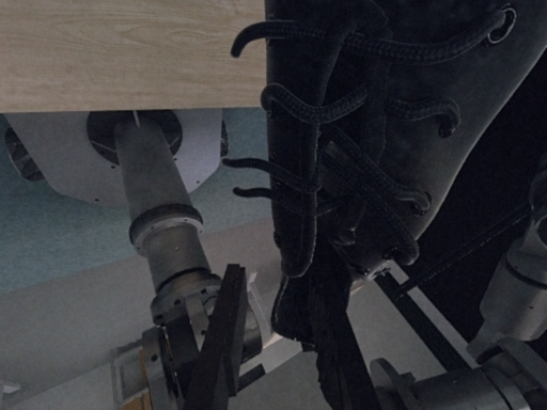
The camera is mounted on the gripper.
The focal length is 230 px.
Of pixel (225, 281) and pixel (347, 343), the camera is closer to pixel (347, 343).
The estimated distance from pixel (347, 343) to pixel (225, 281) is 5.7 centimeters.
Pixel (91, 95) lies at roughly 32.4 centimeters from the camera.
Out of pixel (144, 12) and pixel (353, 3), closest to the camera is pixel (353, 3).
